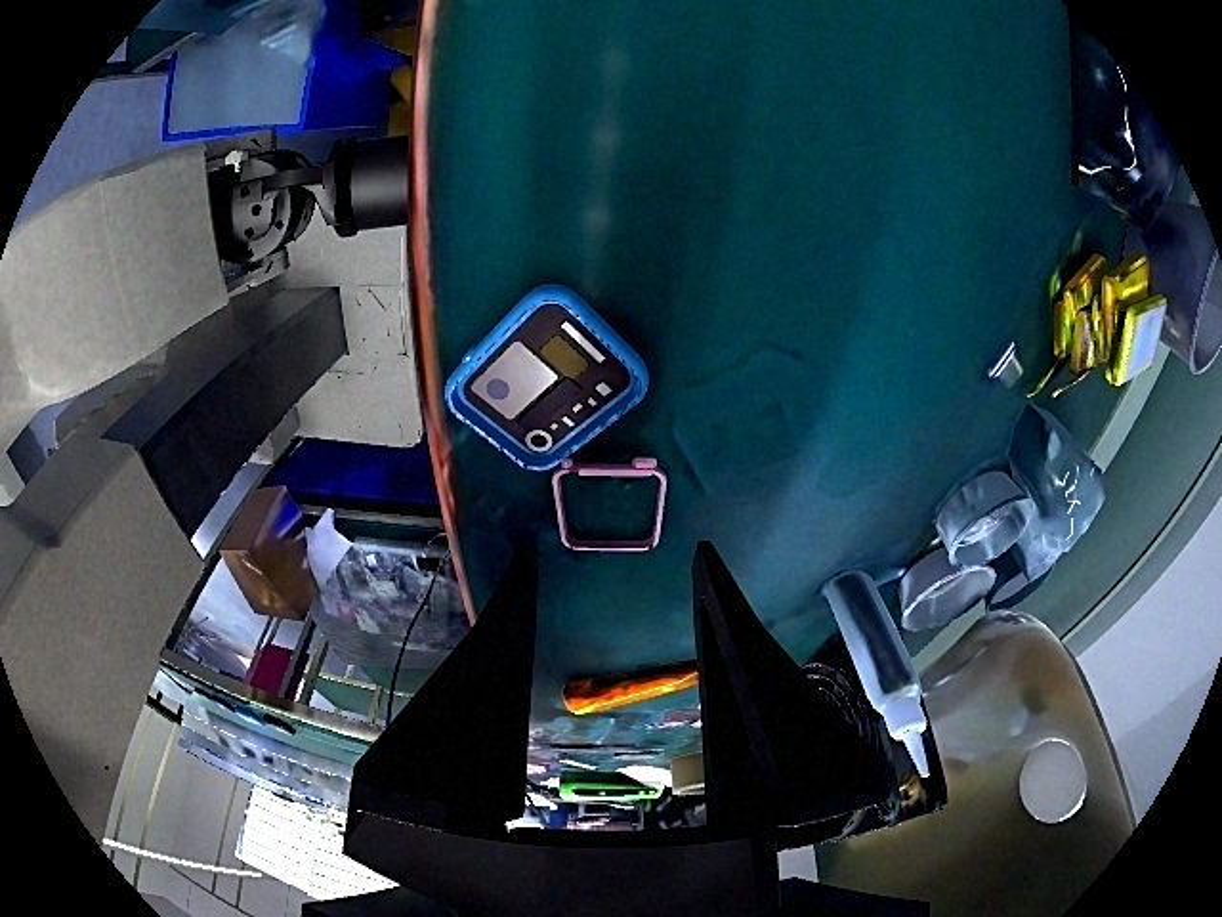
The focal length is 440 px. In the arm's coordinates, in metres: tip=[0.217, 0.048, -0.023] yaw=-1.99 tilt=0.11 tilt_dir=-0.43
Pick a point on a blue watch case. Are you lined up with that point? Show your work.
Blue watch case: pixel (577, 377)
Where the gripper would land: (613, 489)
Error right in the picture: about -0.010 m
Error up in the picture: about 0.044 m
Picture right, in the arm's axes = (cos(yaw), sin(yaw)) = (cos(-1.99), sin(-1.99)) = (-0.407, -0.913)
Picture up, in the arm's axes = (-sin(yaw), cos(yaw)) = (0.913, -0.407)
Move = error right * picture right + error up * picture up = -0.010 * (-0.407, -0.913) + 0.044 * (0.913, -0.407) = (0.044, -0.009) m
Goal = tip + move = (0.217, 0.048) + (0.044, -0.009) = (0.261, 0.039) m
Length of the move = sqrt(0.044^2 + (-0.009)^2) = 0.045 m
Lined up (within 0.02 m)? 0.045 >= 0.02, so no
